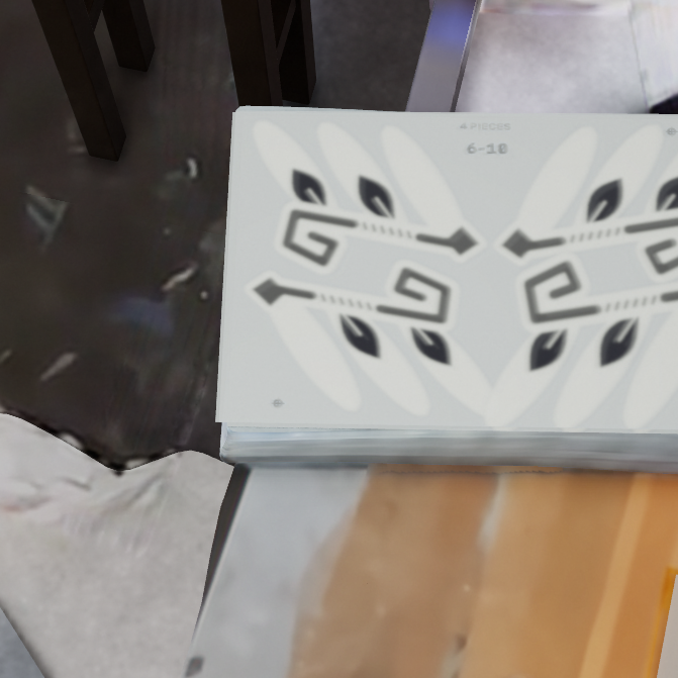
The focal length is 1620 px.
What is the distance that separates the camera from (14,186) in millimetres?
1830

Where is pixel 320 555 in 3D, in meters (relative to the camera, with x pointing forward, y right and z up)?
(0.689, -0.008, -0.092)

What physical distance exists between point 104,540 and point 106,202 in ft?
1.312

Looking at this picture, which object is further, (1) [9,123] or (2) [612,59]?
(1) [9,123]

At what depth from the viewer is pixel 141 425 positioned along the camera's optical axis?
5.657 ft

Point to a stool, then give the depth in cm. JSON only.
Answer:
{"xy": [65, 22], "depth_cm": 156.2}

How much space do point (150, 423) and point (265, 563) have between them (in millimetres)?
1050

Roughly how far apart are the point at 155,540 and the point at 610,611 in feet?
3.343

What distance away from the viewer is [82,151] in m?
1.843

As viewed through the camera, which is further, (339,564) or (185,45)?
(185,45)

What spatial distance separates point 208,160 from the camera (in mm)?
1835

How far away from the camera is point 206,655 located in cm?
67.6

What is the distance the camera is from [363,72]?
6.133 ft

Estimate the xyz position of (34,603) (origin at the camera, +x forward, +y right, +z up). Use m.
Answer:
(1.609, -0.303, -0.264)

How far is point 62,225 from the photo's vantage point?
1.811 metres

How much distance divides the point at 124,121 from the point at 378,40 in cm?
30.9

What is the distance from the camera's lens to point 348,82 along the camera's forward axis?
1.865 meters

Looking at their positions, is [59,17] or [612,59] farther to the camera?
[59,17]
